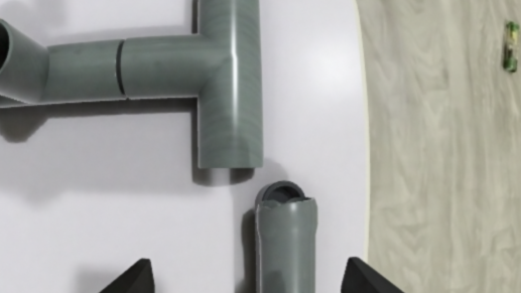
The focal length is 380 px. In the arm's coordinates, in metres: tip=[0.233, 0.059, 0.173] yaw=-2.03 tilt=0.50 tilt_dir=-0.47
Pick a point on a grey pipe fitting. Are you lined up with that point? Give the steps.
Grey pipe fitting: at (16, 74)
Where the gripper would land: (243, 229)
Offset right in the picture ≈ -0.099 m
Offset up in the picture ≈ 0.072 m
Picture right, in the arm's axes = (cos(yaw), sin(yaw)) = (cos(-2.03), sin(-2.03)) = (-0.443, -0.896)
Picture up, in the arm's axes = (-sin(yaw), cos(yaw)) = (0.896, -0.443)
Move = offset right * picture right + offset up * picture up = -0.099 * (-0.443, -0.896) + 0.072 * (0.896, -0.443) = (0.108, 0.057) m
Goal = tip + move = (0.233, 0.059) + (0.108, 0.057) = (0.341, 0.116) m
Distance to move = sqrt(0.108^2 + 0.057^2) = 0.122 m
Lined up (within 0.02 m)? 0.122 >= 0.02, so no
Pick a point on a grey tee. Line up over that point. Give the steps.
Grey tee: at (236, 43)
Where the gripper would land: (243, 229)
Offset right in the picture ≈ -0.005 m
Offset up in the picture ≈ 0.089 m
Picture right, in the arm's axes = (cos(yaw), sin(yaw)) = (cos(-2.03), sin(-2.03)) = (-0.443, -0.896)
Picture up, in the arm's axes = (-sin(yaw), cos(yaw)) = (0.896, -0.443)
Move = offset right * picture right + offset up * picture up = -0.005 * (-0.443, -0.896) + 0.089 * (0.896, -0.443) = (0.082, -0.035) m
Goal = tip + move = (0.233, 0.059) + (0.082, -0.035) = (0.315, 0.024) m
Distance to move = sqrt(0.082^2 + (-0.035)^2) = 0.089 m
Lined up already (within 0.02 m)? 0.089 >= 0.02, so no
